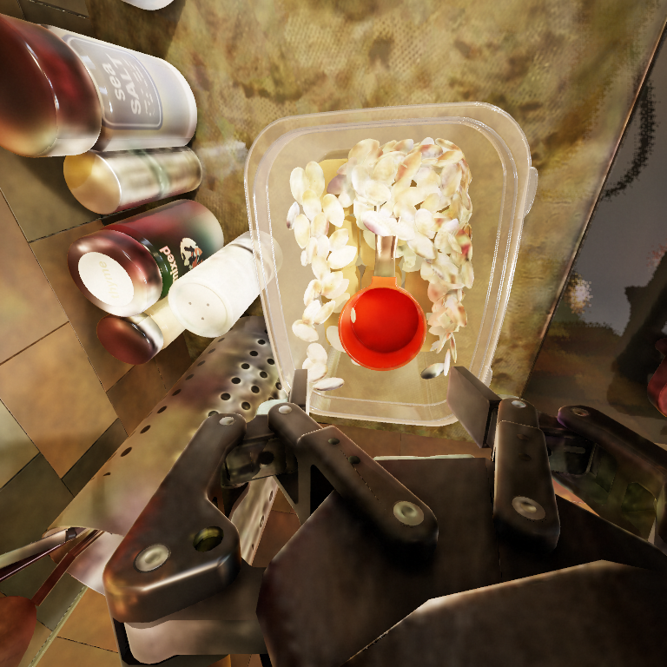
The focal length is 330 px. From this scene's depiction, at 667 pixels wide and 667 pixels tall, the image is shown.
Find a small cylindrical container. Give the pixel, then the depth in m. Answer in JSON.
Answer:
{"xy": [134, 175], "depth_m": 0.169}

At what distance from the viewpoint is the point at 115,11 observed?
18.9 centimetres

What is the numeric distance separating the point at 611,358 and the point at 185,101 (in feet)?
1.074

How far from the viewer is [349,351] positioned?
20.8 centimetres

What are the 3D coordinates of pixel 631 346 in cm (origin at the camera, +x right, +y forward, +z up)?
(20.8, 23.2, -0.9)

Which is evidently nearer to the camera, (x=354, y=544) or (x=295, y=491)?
(x=354, y=544)

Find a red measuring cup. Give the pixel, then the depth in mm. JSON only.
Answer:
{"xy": [379, 324], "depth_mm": 232}

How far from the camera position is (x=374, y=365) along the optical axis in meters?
0.210

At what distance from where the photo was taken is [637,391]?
24.9 centimetres

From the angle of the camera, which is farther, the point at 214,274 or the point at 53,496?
the point at 53,496

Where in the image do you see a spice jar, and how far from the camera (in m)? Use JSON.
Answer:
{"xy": [133, 88], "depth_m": 0.156}

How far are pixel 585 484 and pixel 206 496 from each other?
0.396ft

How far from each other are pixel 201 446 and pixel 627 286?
0.856 feet

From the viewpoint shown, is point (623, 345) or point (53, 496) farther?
point (623, 345)

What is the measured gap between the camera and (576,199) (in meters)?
0.196

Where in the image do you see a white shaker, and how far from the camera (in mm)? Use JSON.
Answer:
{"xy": [201, 301], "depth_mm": 177}

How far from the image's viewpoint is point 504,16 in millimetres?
161

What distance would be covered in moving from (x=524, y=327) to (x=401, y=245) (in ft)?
0.396

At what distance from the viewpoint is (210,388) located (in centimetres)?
20.5

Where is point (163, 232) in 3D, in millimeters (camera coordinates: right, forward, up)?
(-98, 193, 59)

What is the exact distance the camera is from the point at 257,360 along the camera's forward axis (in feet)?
0.771
